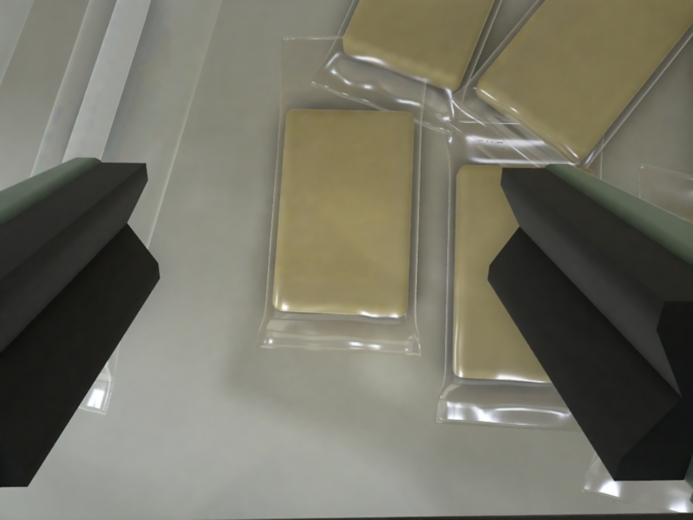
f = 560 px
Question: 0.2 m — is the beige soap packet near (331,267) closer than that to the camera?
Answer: Yes.

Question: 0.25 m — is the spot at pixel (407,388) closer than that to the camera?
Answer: Yes.

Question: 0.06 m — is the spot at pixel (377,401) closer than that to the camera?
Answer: No.

